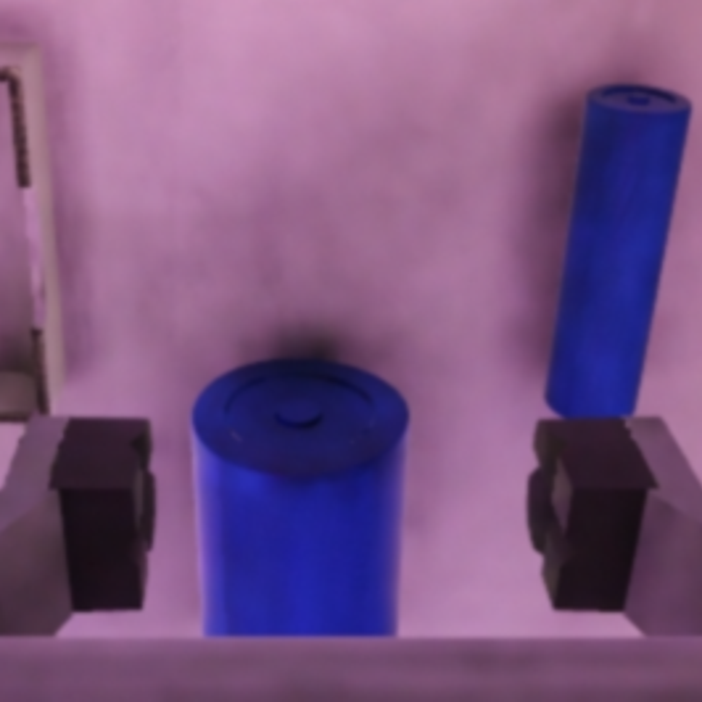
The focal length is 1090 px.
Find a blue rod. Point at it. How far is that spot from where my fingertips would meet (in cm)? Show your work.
Where the fingertips would meet: pixel (341, 455), depth ≈ 14.0 cm
Blue rod: pixel (605, 193), depth ≈ 14.8 cm
Ahead = object depth - fingertip depth = 14.8 - 14.0 = 0.8 cm
Right of the fingertips ≈ 3.6 cm
Down from the fingertips ≈ -3.4 cm
Straight-line distance = sqrt(ahead^2 + right^2 + down^2) = sqrt(0.8^2 + 3.6^2 + (-3.4)^2) = 5.0 cm
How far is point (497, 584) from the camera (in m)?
0.197
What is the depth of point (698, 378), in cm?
17.6
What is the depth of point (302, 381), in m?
0.169
